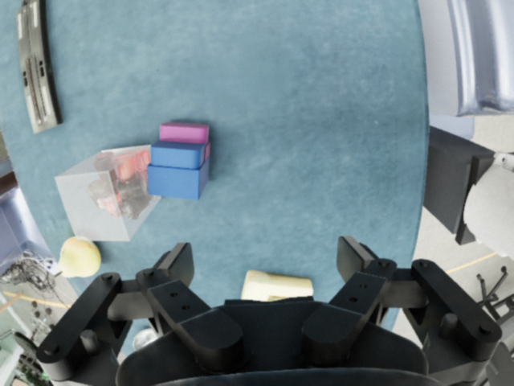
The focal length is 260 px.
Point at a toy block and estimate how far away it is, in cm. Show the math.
Location: (181, 168)
Opposite edges: (177, 197), (178, 142)
Size in the image = sqrt((178 - 177)**2 + (197 - 142)**2) = 55 px
Real size ~ 6.4 cm
Distance = focal length * real size / size in the image = 260 * 6.4 / 55 = 30.3 cm
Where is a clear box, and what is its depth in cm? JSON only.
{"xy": [121, 198], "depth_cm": 25.1}
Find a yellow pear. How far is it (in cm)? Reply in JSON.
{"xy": [79, 251], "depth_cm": 34.7}
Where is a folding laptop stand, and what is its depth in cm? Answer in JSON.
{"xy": [38, 65], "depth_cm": 25.5}
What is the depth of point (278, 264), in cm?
40.8
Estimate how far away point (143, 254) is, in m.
0.406
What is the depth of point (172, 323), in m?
0.065
